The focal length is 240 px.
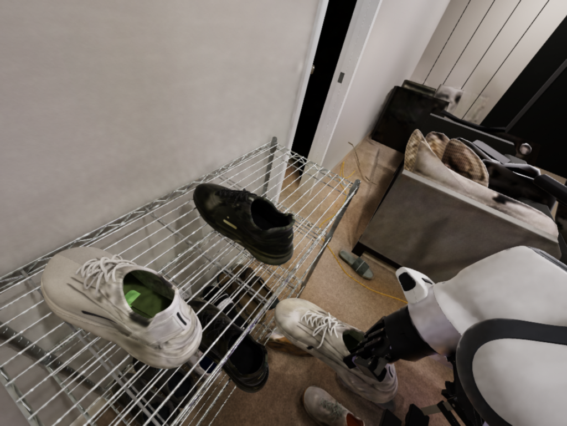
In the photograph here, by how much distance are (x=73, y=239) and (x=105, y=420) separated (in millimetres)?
902

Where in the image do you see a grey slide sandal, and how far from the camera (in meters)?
[356, 265], 1.655 meters

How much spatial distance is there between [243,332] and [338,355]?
197 millimetres

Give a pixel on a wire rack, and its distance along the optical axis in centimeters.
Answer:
(26,348), 35.1 centimeters

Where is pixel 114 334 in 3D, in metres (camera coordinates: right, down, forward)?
(-0.257, 0.186, 0.360)

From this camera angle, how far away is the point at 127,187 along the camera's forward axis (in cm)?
54.7

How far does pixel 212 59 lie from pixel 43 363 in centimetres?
81.9

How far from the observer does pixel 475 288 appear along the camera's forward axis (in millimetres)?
292

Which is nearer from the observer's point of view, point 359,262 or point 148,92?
point 148,92

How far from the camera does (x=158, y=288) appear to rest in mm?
396

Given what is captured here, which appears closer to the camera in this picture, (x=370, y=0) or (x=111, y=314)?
(x=111, y=314)

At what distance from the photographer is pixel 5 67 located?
1.009 ft

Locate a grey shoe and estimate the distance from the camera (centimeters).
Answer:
[334, 414], 98.9 centimeters

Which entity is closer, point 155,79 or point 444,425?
point 155,79

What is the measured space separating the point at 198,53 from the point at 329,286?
1.41 metres

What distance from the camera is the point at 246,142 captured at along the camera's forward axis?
33.99 inches

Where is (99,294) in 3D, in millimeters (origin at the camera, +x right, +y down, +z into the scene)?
(-267, 119, 343)

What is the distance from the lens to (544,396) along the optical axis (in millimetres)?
173

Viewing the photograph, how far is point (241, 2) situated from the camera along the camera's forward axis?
1.809 feet

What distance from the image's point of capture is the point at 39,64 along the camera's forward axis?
0.33 m
